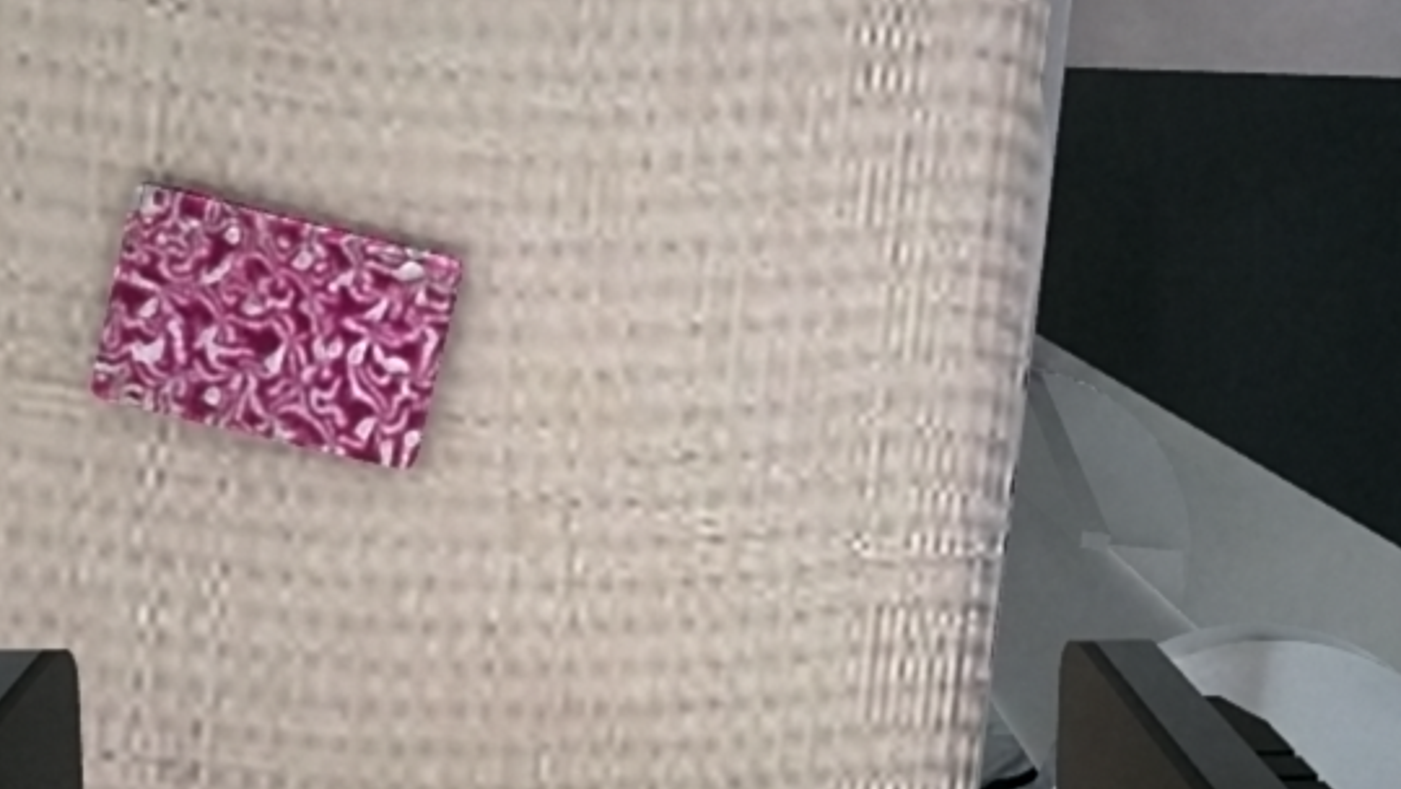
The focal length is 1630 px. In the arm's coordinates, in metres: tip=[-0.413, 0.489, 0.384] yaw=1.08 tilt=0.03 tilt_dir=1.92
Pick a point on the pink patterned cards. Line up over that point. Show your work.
Pink patterned cards: pixel (348, 372)
Spot straight below the gripper: (561, 278)
Offset right in the image ≈ -0.057 m
Offset up in the image ≈ -0.023 m
Image right, in the arm's axes = (cos(yaw), sin(yaw)) = (cos(1.08), sin(1.08)) = (0.471, 0.882)
Image up, in the arm's axes = (-sin(yaw), cos(yaw)) = (-0.882, 0.471)
Move = offset right × image right + offset up × image up = -0.057 × (0.471, 0.882) + (-0.023) × (-0.882, 0.471) = (-0.007, -0.061) m
New position = tip + move = (-0.413, 0.489) + (-0.007, -0.061) = (-0.420, 0.428) m
Distance to move = √((-0.007)² + (-0.061)²) = 0.061 m
Lined up before the move (within 0.02 m)? 0.061 ≥ 0.02, so no
